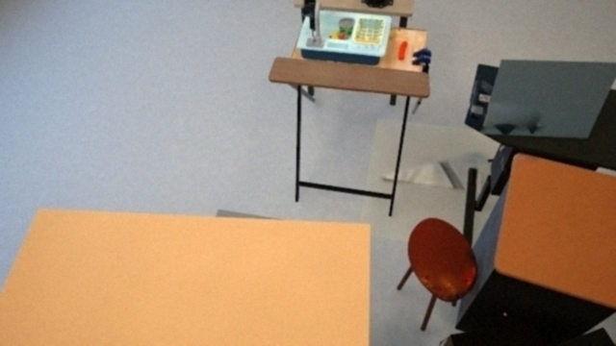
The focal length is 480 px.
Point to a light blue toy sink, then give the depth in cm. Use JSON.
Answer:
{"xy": [359, 52], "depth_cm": 207.4}

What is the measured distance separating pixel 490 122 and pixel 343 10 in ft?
3.111

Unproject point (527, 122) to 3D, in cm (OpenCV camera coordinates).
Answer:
(89.1, -20.5, 194.7)

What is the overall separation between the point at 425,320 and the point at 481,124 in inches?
35.01

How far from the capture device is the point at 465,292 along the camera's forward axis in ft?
6.051

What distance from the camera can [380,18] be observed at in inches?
85.73

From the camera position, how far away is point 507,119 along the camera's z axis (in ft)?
6.396

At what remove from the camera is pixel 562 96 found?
6.093 feet

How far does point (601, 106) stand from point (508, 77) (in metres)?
0.388

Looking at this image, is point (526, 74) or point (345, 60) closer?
point (526, 74)

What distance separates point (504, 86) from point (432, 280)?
0.801 m

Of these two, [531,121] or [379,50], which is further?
[379,50]

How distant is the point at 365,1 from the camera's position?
7.933 feet

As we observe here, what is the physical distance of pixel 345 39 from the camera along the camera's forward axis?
7.118ft

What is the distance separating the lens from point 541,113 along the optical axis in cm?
191.5

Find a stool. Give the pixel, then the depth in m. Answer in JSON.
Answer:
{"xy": [447, 246], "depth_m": 1.956}

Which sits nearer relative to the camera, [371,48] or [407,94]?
[407,94]

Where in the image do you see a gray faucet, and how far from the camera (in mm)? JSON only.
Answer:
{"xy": [318, 36], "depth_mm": 2062}

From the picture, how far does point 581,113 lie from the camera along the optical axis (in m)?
1.895

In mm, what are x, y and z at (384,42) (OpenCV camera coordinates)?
(334, -569, 2097)
